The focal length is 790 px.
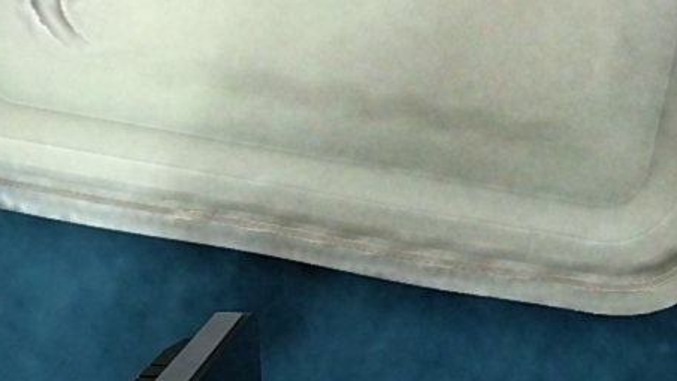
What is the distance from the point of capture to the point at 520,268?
0.153m

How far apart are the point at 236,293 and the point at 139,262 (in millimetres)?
21

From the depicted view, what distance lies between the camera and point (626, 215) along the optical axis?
14.7 centimetres

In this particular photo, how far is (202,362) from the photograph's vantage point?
132mm

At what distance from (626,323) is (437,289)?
0.040 m

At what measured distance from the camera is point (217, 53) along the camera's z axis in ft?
0.514

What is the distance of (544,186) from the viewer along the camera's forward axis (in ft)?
0.496

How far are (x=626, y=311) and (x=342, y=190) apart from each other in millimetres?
60

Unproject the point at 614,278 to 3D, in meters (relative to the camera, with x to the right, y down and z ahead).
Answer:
(0.054, 0.017, 0.149)

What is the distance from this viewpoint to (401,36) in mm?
149

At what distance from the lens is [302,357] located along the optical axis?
0.565ft

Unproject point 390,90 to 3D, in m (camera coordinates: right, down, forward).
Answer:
(0.010, -0.019, 0.151)

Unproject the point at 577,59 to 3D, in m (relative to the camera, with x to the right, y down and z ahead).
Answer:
(0.045, -0.025, 0.143)

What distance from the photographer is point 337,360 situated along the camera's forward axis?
0.560 feet

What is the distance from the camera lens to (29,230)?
177mm

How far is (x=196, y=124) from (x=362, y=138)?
33 mm
